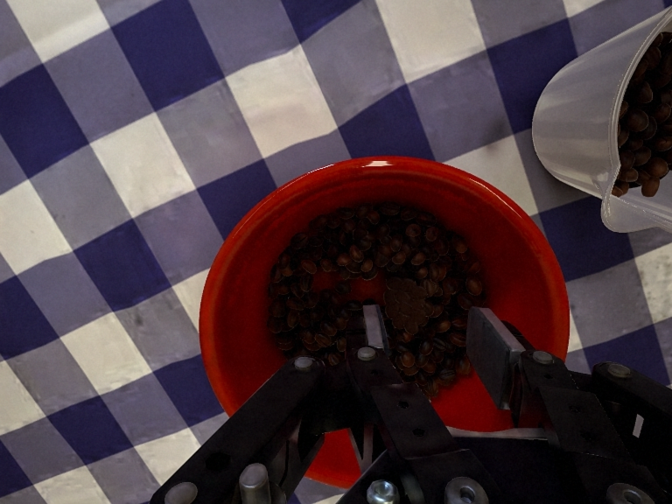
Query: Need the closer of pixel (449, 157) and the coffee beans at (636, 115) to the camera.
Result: the coffee beans at (636, 115)
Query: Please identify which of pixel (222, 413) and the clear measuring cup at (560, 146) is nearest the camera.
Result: the clear measuring cup at (560, 146)
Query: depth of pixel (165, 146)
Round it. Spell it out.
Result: twenty-two centimetres
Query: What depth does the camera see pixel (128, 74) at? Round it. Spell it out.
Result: twenty-one centimetres
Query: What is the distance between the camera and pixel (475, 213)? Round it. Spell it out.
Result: eighteen centimetres
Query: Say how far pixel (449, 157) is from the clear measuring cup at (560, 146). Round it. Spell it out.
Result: five centimetres
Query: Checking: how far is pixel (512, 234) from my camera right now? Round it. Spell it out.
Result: seventeen centimetres
